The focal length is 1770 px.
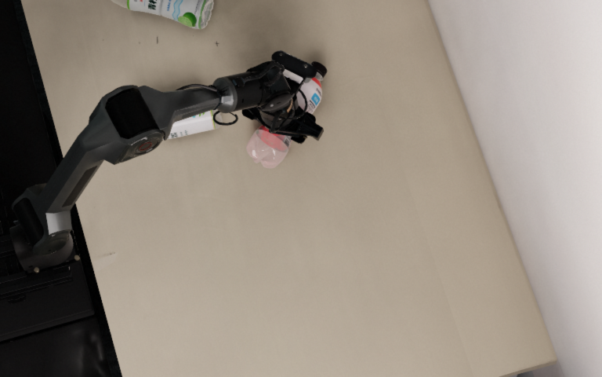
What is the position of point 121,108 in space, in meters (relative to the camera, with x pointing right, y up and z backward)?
(-0.272, 0.120, -2.667)

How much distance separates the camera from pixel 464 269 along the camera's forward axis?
2.972m

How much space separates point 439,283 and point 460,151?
24.2 centimetres

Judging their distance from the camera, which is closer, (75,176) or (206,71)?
(75,176)

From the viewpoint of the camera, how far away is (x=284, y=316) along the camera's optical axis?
2949mm

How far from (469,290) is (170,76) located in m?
0.648

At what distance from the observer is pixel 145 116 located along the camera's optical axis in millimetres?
2666

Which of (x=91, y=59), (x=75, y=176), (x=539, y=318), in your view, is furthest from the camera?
(x=91, y=59)

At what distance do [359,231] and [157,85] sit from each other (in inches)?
17.58

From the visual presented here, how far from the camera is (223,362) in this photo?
9.593ft

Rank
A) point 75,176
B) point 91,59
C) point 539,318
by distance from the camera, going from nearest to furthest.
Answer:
point 75,176 < point 539,318 < point 91,59

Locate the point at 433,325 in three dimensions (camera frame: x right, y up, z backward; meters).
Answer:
(0.221, -0.228, -2.938)

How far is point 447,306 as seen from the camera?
2.949 metres

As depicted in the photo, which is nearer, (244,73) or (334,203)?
(244,73)

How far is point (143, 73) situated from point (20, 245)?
0.412 metres

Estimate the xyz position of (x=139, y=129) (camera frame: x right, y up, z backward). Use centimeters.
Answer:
(-24.2, 8.8, -265.3)

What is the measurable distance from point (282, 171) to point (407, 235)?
24.2 cm

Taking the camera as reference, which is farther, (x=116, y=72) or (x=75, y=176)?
(x=116, y=72)

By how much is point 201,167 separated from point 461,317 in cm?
51.6

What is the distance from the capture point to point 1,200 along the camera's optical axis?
3.078 m

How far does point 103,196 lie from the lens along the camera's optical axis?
3.032m

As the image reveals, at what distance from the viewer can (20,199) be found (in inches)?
112.00

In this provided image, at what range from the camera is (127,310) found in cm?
295.9
